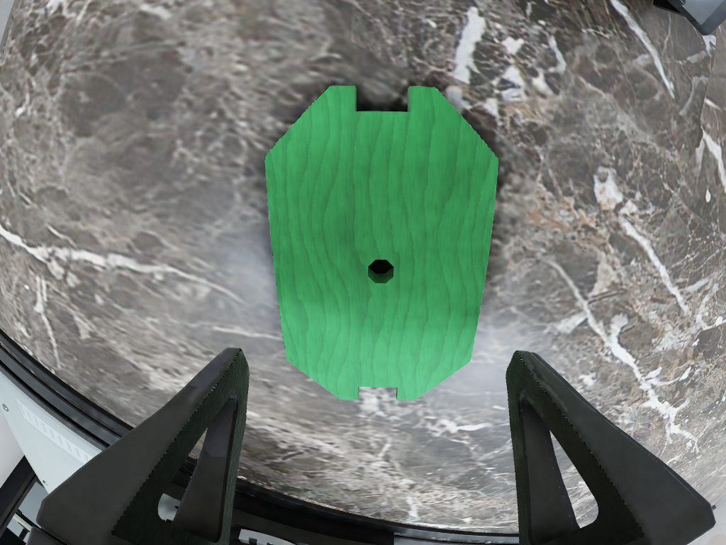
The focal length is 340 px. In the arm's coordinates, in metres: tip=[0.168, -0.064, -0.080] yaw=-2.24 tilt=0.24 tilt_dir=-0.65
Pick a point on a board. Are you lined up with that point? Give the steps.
Board: pixel (320, 194)
Going straight down, the gripper lands at: (381, 336)
Offset right in the picture: about -0.020 m
Offset up in the picture: about 0.049 m
Picture right, in the arm's axes = (cos(yaw), sin(yaw)) = (cos(-2.24), sin(-2.24)) = (-0.620, -0.784)
Picture up, in the arm's axes = (-sin(yaw), cos(yaw)) = (0.784, -0.620)
Move = offset right * picture right + offset up * picture up = -0.020 * (-0.620, -0.784) + 0.049 * (0.784, -0.620) = (0.051, -0.015) m
Target = tip + move = (0.168, -0.064) + (0.051, -0.015) = (0.219, -0.079) m
Length of the move = sqrt(0.051^2 + (-0.015)^2) = 0.053 m
Lined up (within 0.02 m)? 0.053 >= 0.02, so no
